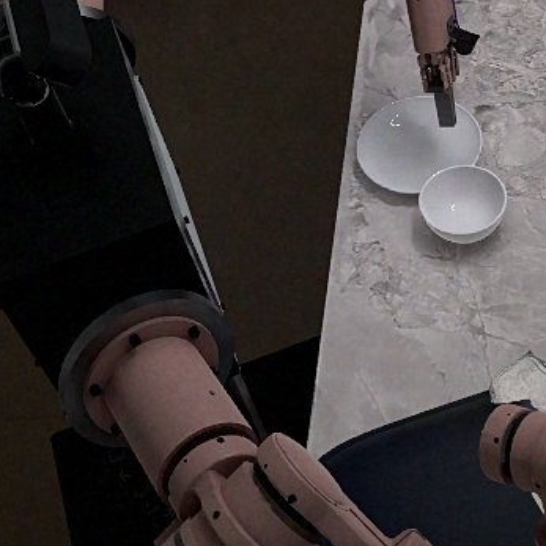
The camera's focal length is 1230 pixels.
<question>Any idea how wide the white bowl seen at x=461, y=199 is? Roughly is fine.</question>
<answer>0.1 metres.</answer>
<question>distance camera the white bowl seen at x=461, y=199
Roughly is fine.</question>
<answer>1.7 metres.</answer>
